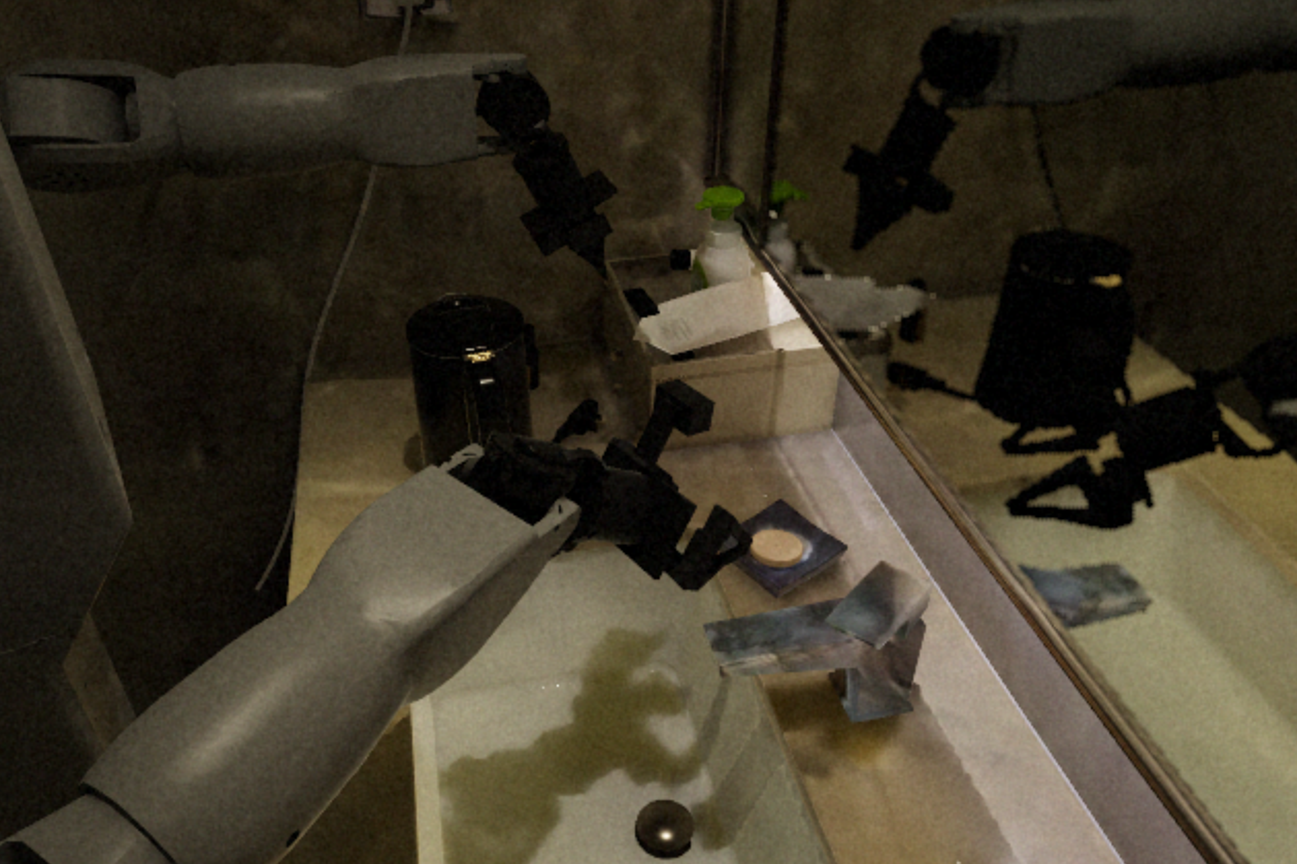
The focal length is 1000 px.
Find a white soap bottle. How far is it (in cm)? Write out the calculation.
Pixel: (718, 264)
Endpoints: (707, 223), (722, 284)
Size in pixels = sqrt((722 - 707)^2 + (284 - 223)^2) = 63 px
Actual size ≈ 6.7 cm
Distance from the camera = focal length * actual size / size in pixels = 1000 * 6.7 / 63 = 106.3 cm
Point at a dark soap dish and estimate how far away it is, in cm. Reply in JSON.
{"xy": [827, 551], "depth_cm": 92.4}
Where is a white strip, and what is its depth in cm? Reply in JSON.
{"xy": [757, 306], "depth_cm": 107.3}
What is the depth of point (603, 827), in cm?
89.4
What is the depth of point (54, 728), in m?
0.560
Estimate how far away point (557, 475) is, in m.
0.671
